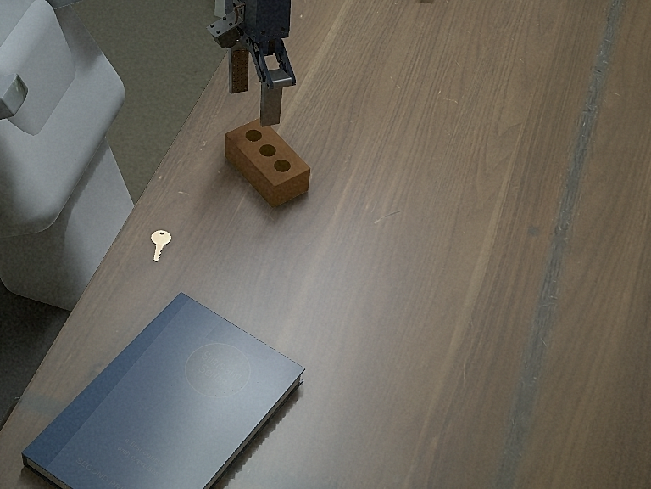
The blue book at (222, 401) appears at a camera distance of 122 centimetres.
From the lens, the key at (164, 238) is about 138 centimetres away.
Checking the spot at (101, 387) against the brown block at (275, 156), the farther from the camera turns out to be the brown block at (275, 156).
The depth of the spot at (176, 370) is 124 centimetres.
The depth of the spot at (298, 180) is 142 centimetres.
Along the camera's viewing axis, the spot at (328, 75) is 158 centimetres out.
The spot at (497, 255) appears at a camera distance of 141 centimetres.
